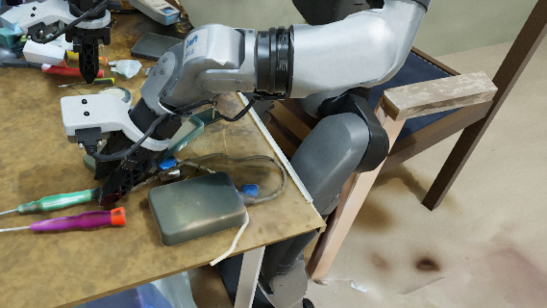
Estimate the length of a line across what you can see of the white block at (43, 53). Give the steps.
Real size ≈ 7.2 cm
Edges: (23, 50), (68, 57)
Size in the image = √((68 - 23)² + (57 - 50)²) = 46 px
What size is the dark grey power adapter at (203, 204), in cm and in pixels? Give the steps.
Real size ≈ 11.3 cm
Edges: (153, 219), (243, 193)
Size in the image = √((243 - 153)² + (219 - 193)²) = 94 px
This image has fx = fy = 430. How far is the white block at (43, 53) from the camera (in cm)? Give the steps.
Distance from the camera = focal length · real size / size in the image = 430 · 7.2 / 46 = 67.3 cm
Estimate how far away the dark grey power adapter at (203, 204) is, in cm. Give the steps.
Distance from the camera = focal length · real size / size in the image = 430 · 11.3 / 94 = 51.7 cm
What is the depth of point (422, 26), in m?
2.060
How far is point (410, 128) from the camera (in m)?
1.046
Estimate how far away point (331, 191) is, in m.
0.694
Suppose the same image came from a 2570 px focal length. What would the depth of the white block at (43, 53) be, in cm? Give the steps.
Distance from the camera = focal length · real size / size in the image = 2570 · 7.2 / 46 = 402.3 cm
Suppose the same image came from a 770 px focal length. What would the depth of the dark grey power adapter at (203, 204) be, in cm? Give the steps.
Distance from the camera = focal length · real size / size in the image = 770 · 11.3 / 94 = 92.6 cm
